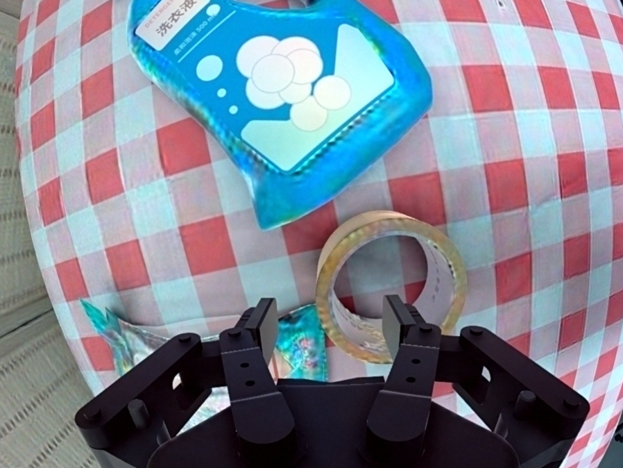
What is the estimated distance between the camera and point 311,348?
224 mm

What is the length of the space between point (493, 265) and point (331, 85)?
185 millimetres

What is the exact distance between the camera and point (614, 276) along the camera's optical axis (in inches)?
8.46

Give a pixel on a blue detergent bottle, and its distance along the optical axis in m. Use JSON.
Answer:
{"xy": [313, 95], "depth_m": 0.163}

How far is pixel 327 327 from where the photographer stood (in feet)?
0.585

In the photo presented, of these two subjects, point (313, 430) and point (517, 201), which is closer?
point (313, 430)

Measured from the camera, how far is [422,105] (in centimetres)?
16.4

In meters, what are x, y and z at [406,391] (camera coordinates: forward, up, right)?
(0.064, -0.037, 0.022)

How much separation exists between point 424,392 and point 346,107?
0.486 ft

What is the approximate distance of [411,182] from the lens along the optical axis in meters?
0.213

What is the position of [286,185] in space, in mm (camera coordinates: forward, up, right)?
(172, 27, -14)

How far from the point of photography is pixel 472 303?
226mm

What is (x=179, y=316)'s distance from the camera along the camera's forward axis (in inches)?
9.37

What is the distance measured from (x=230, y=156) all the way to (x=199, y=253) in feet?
0.290

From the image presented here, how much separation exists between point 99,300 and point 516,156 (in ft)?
1.273

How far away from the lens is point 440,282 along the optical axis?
19.5cm

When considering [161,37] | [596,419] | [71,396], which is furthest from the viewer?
[71,396]
